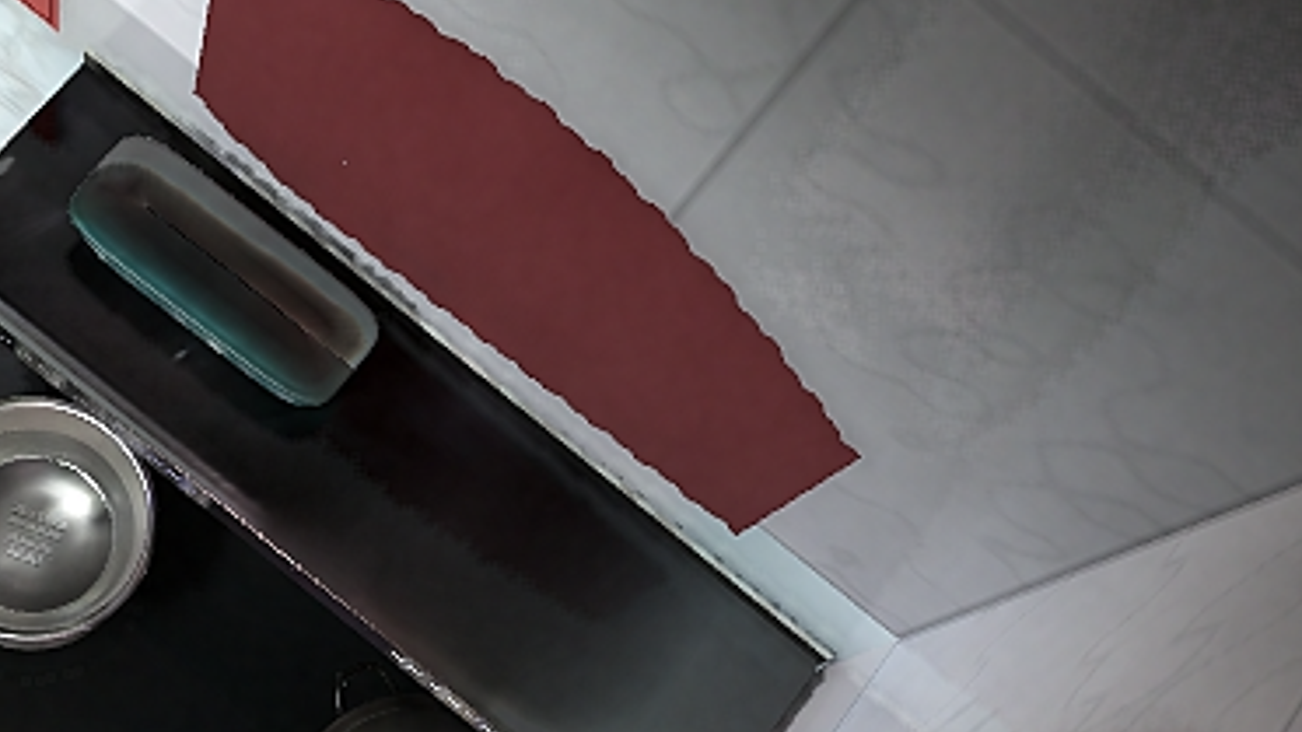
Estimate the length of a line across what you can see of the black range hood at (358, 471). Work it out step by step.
Actual size ≈ 25.0 cm
Endpoints: (280, 568), (448, 361)
Size in pixels = √((448 − 280)² + (568 − 361)²) = 267 px
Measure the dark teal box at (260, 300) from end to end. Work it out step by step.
Actual size ≈ 28.9 cm
Endpoints: (94, 171), (353, 373)
Size in pixels = √((353 − 94)² + (373 − 171)²) = 328 px
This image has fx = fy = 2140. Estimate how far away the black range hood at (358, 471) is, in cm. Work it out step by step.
Distance = focal length × actual size ÷ size in pixels = 2140 × 25.0 ÷ 267 = 200.4 cm
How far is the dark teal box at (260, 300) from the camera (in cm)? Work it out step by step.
Distance = focal length × actual size ÷ size in pixels = 2140 × 28.9 ÷ 328 = 188.6 cm
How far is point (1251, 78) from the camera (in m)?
1.020
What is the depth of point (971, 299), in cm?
134.3
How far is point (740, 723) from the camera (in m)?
1.991
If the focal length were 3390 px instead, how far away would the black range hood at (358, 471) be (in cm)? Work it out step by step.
Distance = focal length × actual size ÷ size in pixels = 3390 × 25.0 ÷ 267 = 317.4 cm
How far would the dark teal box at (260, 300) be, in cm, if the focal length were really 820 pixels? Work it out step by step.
Distance = focal length × actual size ÷ size in pixels = 820 × 28.9 ÷ 328 = 72.2 cm
